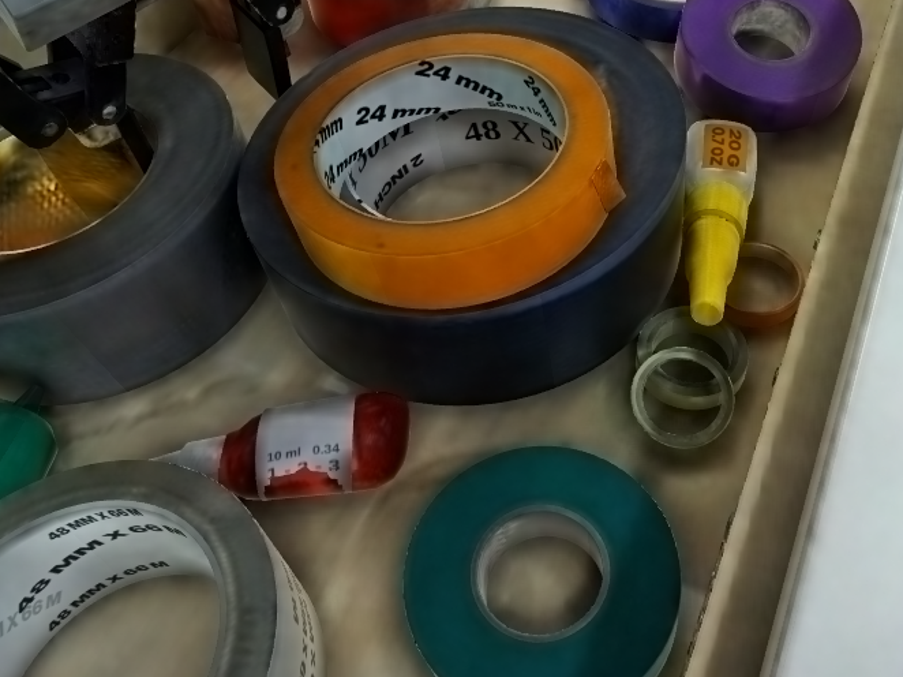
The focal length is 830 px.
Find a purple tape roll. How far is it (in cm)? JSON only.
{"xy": [750, 94], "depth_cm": 32.0}
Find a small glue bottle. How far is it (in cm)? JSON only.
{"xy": [284, 444], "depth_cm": 23.6}
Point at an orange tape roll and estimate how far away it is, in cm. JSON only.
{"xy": [517, 235], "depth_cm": 22.1}
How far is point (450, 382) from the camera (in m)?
0.26
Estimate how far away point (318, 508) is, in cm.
25.4
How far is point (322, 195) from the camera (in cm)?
24.0
